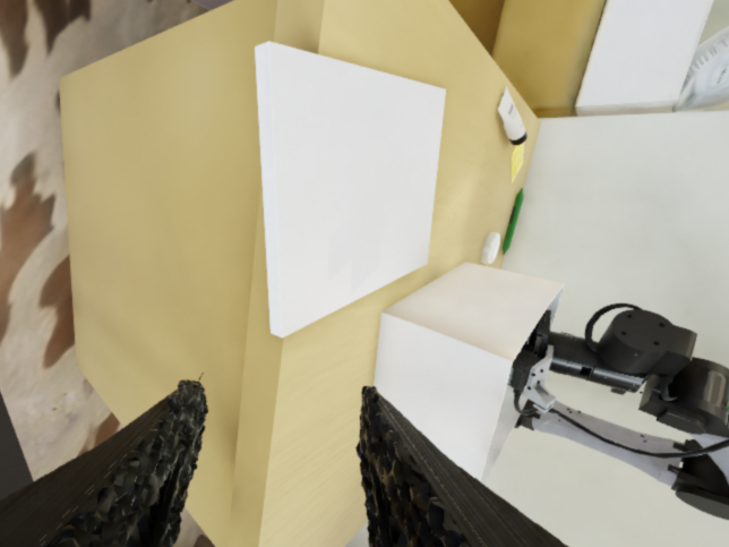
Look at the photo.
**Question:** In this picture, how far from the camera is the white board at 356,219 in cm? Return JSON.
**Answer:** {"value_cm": 33.4}

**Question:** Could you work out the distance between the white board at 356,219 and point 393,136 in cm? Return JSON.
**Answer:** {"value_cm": 9.4}

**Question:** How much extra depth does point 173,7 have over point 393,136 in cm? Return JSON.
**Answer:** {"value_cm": 42.9}

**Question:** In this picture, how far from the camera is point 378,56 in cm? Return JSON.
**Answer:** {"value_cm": 32.0}

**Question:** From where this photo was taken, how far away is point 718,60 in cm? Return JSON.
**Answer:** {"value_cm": 75.6}

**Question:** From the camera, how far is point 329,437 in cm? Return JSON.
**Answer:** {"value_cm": 41.9}

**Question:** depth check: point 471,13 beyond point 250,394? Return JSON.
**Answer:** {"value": true}

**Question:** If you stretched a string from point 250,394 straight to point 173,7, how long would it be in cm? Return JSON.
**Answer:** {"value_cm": 97.2}

